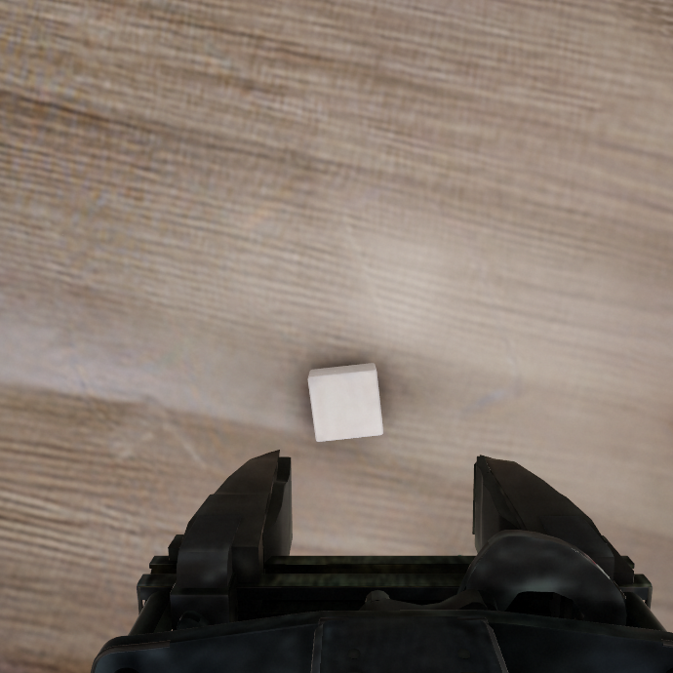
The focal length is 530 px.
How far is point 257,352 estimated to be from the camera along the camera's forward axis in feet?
0.797

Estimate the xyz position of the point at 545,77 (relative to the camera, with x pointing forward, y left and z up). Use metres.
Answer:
(0.221, -0.088, 0.109)

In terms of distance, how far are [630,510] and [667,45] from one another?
0.683 feet

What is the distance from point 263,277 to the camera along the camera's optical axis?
237 millimetres

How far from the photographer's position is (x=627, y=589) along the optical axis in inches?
4.04

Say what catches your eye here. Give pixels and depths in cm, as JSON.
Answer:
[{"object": "small white block", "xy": [335, 397], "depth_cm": 22.9}]

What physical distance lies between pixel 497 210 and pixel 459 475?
12.3cm

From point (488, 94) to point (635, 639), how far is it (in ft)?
0.673

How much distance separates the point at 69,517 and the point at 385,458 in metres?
0.153

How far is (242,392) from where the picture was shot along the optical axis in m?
0.246

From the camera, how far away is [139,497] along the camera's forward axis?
0.256 m

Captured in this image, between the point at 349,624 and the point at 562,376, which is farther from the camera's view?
the point at 562,376

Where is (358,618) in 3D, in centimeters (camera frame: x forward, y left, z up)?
(8.6, -0.4, -4.5)

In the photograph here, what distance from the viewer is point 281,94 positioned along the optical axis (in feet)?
0.735

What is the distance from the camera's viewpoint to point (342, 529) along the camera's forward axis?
25.7cm

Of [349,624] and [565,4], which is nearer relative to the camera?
[349,624]

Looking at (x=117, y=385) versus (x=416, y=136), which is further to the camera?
(x=117, y=385)

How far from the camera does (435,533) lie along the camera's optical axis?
257 millimetres
